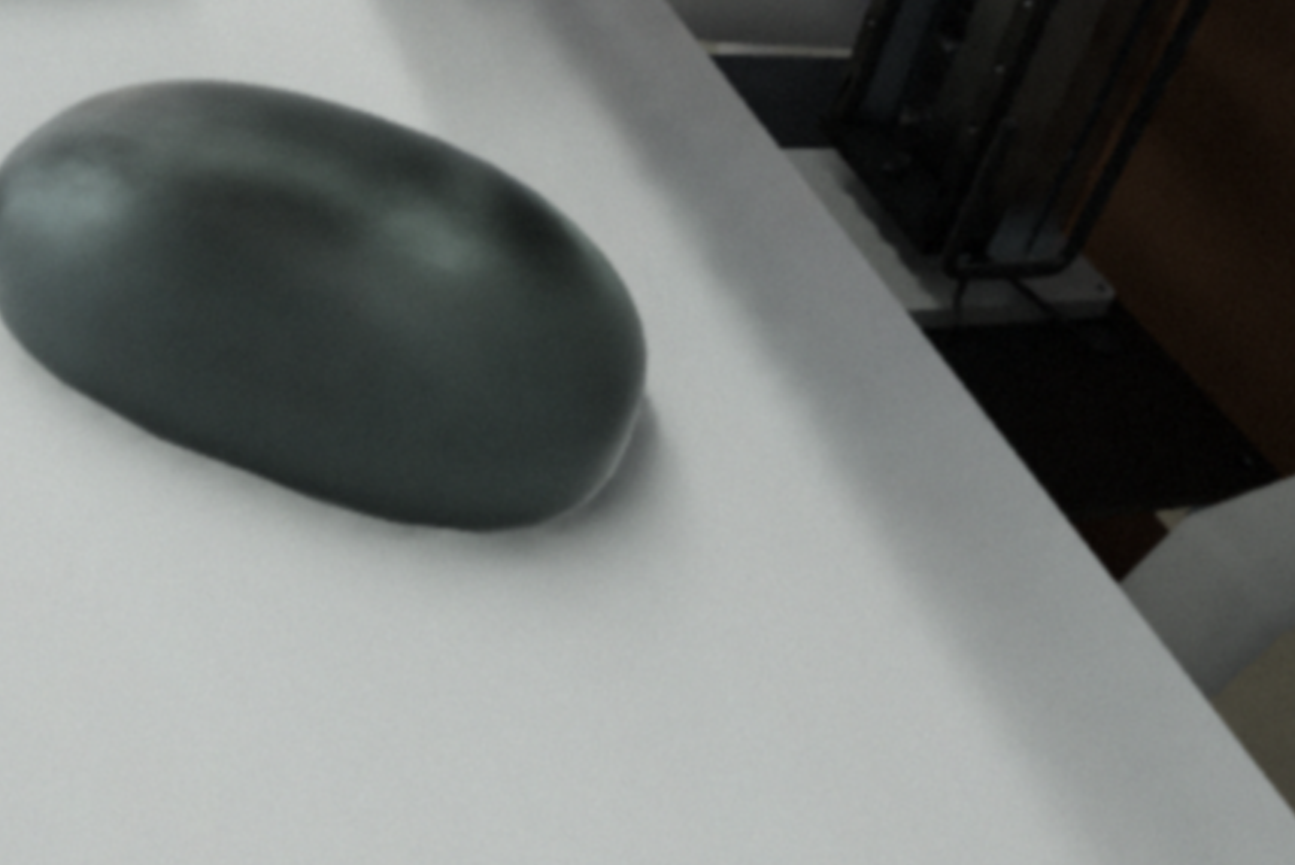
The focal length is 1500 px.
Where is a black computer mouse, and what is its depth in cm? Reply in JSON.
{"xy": [228, 204], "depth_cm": 20.3}
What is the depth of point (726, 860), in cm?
17.9
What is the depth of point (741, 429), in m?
0.242
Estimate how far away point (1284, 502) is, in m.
0.470
